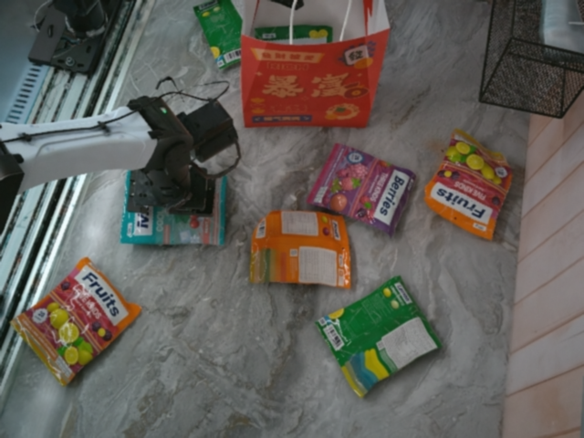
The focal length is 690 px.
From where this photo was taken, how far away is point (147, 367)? 101 centimeters
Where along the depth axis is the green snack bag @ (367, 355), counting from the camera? 101 centimeters
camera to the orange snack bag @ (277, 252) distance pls 106 centimeters
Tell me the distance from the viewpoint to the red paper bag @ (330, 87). 105 centimeters
